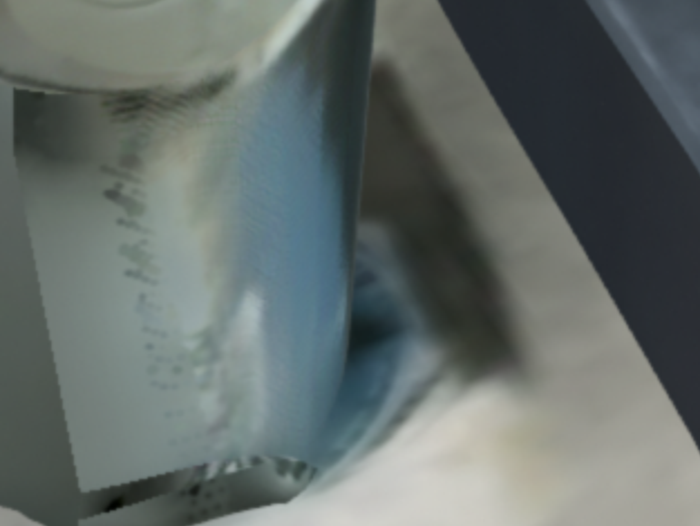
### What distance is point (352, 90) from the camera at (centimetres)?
83.6 cm.

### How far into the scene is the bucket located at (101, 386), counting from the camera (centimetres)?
83.7 cm.

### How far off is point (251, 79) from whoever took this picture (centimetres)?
78.8 cm.

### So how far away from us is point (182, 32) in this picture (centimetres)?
79.4 cm.

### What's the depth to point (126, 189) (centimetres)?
78.8 cm.

